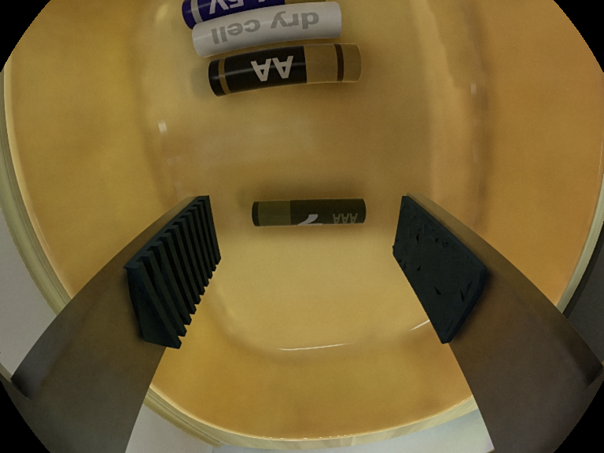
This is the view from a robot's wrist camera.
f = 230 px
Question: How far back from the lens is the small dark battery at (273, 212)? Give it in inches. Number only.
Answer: 3.4

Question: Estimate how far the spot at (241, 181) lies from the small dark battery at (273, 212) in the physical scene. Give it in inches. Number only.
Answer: 0.8

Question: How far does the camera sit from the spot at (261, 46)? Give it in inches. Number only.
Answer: 2.6

